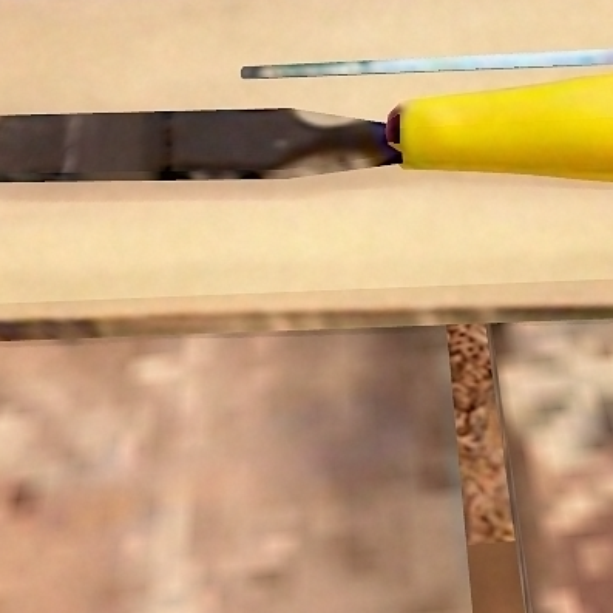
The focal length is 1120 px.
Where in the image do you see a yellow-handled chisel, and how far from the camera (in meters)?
(501, 128), 0.334 meters

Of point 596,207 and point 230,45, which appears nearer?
point 596,207

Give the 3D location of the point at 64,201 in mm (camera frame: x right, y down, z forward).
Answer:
(-79, -34, 370)

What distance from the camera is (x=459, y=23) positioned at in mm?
406

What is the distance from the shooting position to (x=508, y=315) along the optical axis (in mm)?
334

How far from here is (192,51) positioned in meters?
0.415

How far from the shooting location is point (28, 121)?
0.377m

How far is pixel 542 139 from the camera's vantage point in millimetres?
331

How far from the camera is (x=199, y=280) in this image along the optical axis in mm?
339

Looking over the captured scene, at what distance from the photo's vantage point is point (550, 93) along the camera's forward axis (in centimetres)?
33.3

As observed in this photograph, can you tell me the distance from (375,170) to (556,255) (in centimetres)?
6.8

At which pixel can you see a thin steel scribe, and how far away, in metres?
(561, 60), 0.381 metres

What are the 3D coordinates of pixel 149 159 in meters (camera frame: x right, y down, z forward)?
(-0.050, -0.046, 0.356)

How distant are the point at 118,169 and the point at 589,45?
6.67 inches

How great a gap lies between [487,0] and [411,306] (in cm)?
14.4

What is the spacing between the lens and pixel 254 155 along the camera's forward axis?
1.151 feet

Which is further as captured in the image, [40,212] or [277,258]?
[40,212]

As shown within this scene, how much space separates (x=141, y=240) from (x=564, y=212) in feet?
0.430

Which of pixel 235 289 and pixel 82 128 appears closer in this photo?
pixel 235 289
